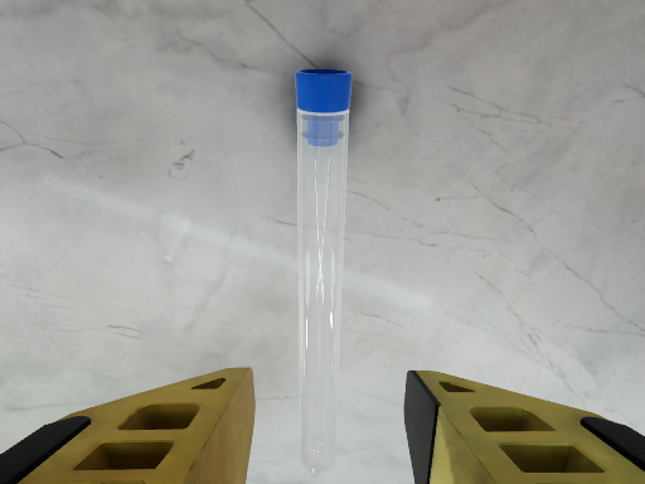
The direct distance between the spot at pixel (119,371) and the clear test tube at (320,203) works out to 114 millimeters.
The photo places the spot at pixel (24,20) at a depth of 126 millimeters.
The spot at pixel (119,371) lies at roughly 182 millimeters from the camera.
The depth of the clear test tube at (320,203) is 134 millimeters.
Along the camera's viewing axis, the spot at pixel (373,174) is 146 millimeters out.
The 3D distance between the spot at pixel (3,299) and the spot at pixel (524,332) comes to 198 millimeters.
The distance from the spot at pixel (284,310) to the spot at pixel (88,400) is 95 millimeters.
